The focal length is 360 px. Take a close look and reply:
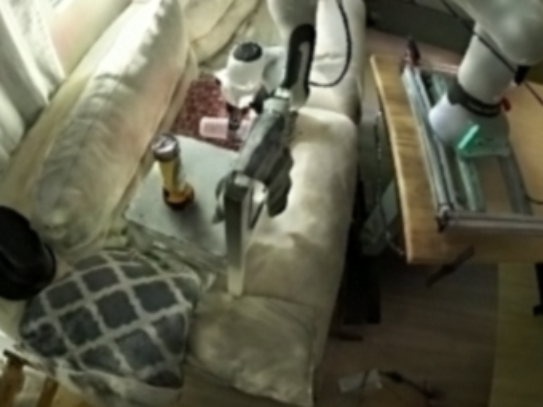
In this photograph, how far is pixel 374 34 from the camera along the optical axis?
231.2cm

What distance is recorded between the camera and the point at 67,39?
0.99 meters

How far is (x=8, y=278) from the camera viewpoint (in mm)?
674

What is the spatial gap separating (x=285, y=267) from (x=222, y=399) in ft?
2.17

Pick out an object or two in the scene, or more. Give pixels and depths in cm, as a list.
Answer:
- grey striped towel (264,157): 56.8 cm
- flashlight (182,198): 73.5 cm
- grey patterned cushion (122,324): 66.1 cm

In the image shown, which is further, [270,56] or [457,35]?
[457,35]

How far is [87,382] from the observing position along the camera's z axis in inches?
23.88

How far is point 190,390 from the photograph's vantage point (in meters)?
1.25

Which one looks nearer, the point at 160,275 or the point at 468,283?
the point at 160,275

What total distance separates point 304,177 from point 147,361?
0.71 m

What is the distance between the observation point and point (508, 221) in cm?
70.5

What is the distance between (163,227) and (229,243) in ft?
0.59

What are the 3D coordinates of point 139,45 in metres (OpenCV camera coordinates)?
(-0.379, -0.482, 0.972)

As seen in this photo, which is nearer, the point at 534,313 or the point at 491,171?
the point at 491,171

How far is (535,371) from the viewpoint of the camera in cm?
129.8

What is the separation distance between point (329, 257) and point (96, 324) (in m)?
0.64

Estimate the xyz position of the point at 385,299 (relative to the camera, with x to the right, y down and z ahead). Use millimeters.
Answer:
(492, 395, 1460)

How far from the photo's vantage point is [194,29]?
1314mm
